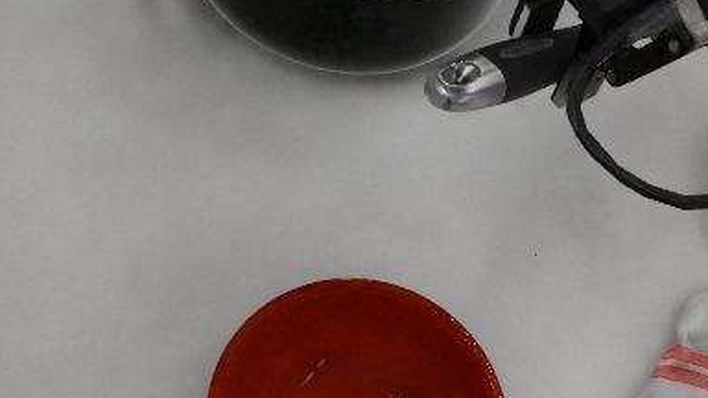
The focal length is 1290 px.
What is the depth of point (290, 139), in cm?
82.4
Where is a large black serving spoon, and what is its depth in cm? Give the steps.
Pixel: (469, 74)
Edge pixels: (496, 42), (515, 99)
Span in the image = √((515 - 496)² + (99 - 42)²) = 60 px
Real span ≈ 2.9 cm
Depth = focal length × real span / span in the image = 1290 × 2.9 / 60 = 62.4 cm
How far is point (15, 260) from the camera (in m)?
0.73
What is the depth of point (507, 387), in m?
0.78
